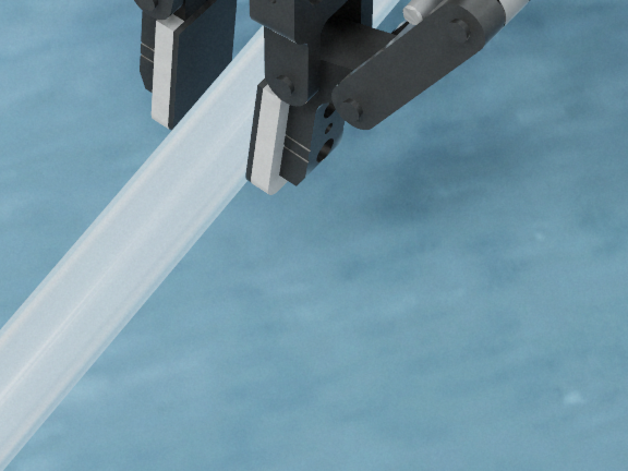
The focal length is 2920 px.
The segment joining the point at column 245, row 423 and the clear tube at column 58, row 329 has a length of 65 mm.
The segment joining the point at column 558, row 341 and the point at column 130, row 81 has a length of 130 mm.
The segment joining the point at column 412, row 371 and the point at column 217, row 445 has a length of 50 mm.
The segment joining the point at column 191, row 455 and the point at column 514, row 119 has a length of 119 mm.
